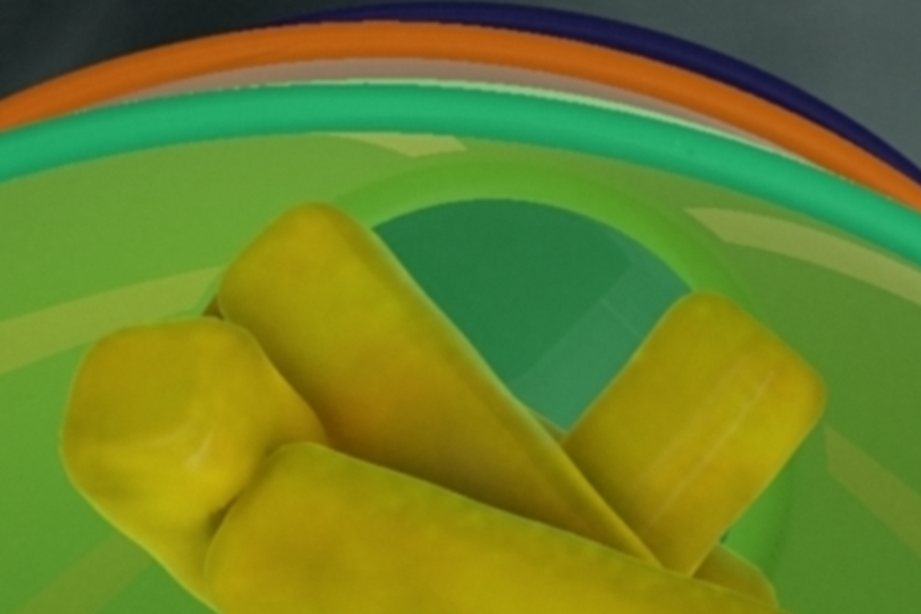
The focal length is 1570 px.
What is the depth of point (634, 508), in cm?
10.5
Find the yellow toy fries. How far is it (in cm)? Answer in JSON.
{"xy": [151, 459], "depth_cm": 8.8}
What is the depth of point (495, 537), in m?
0.085
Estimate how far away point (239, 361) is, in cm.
9.1
